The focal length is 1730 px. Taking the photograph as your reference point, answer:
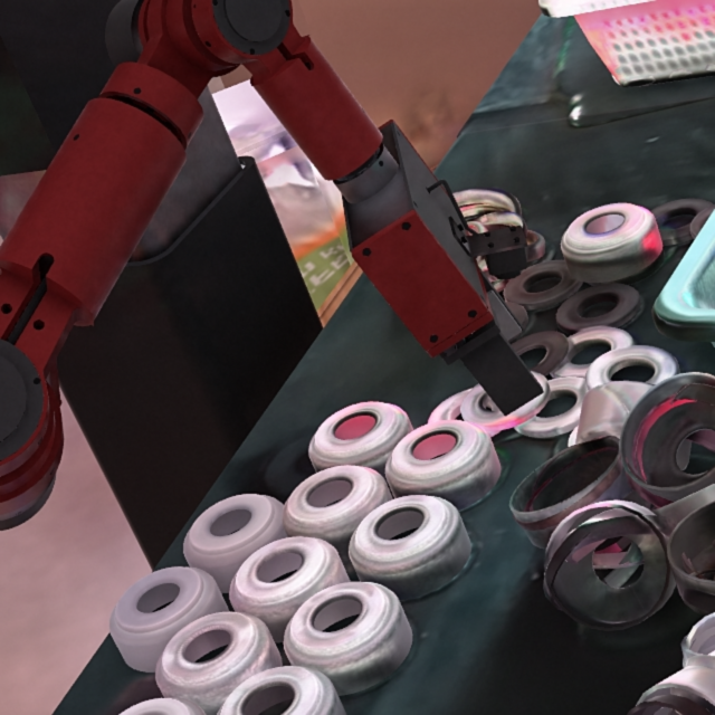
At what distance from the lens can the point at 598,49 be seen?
1.457 m

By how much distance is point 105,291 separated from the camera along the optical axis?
0.942 metres

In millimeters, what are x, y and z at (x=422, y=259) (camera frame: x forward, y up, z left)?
(972, 55, -37)

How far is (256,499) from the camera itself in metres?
1.071

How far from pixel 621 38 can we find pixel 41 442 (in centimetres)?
70.6

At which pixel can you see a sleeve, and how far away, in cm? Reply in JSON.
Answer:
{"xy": [356, 667], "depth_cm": 92.0}

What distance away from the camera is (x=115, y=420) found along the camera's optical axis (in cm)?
138.9

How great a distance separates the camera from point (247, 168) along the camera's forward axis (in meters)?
1.367

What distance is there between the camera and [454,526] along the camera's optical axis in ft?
3.233

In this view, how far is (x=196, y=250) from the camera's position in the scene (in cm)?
130.2

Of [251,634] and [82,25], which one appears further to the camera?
[82,25]

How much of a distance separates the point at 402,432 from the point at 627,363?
0.149 m

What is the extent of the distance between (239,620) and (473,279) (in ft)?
0.777

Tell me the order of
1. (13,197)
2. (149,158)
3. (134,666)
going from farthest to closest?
(13,197) > (134,666) > (149,158)

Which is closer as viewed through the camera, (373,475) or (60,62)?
(373,475)

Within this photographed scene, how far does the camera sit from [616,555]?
0.927m

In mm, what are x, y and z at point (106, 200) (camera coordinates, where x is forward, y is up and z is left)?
(934, 85, 135)

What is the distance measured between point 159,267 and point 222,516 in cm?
25.1
